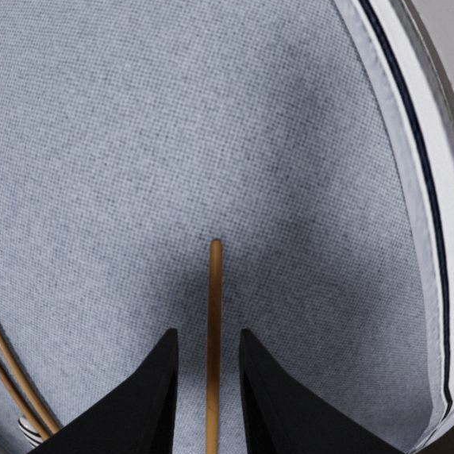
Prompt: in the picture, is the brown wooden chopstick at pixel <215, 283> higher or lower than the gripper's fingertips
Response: higher

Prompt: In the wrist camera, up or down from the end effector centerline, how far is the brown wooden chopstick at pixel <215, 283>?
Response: up: 1.8 cm

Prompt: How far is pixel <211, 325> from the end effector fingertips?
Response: 0.8 cm

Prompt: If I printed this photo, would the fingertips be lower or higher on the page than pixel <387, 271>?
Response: lower

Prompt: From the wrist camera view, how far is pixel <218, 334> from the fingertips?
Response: 0.8 cm

